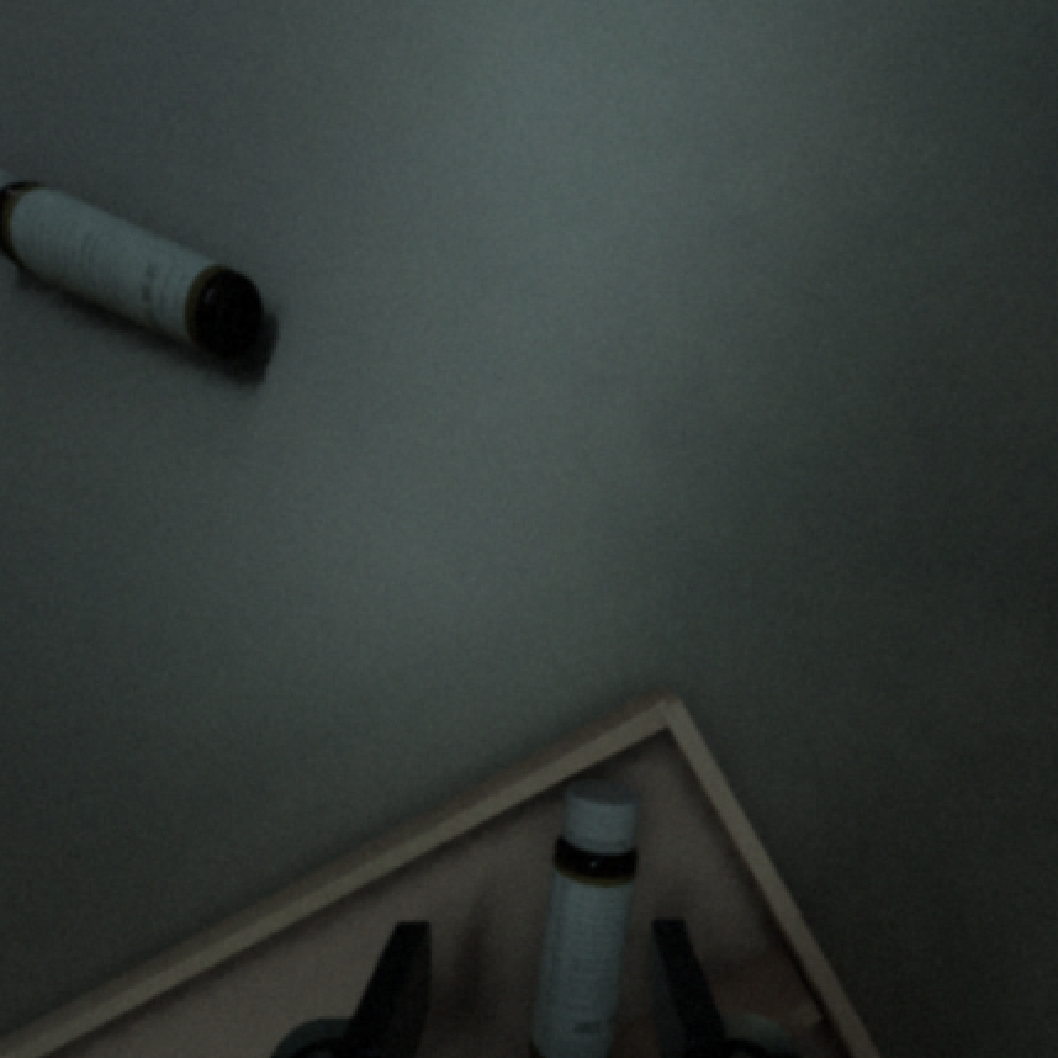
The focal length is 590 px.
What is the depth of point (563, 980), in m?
0.158
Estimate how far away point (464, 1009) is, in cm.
18.4
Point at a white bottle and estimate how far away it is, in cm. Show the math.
Position in the image: (62, 247)
Opposite edges: (100, 305), (136, 227)
Apparent size = √((136 - 100)² + (305 - 227)²) = 86 px
Real size ≈ 2.3 cm
Distance = focal length × real size / apparent size = 590 × 2.3 / 86 = 15.8 cm
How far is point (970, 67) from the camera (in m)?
0.173
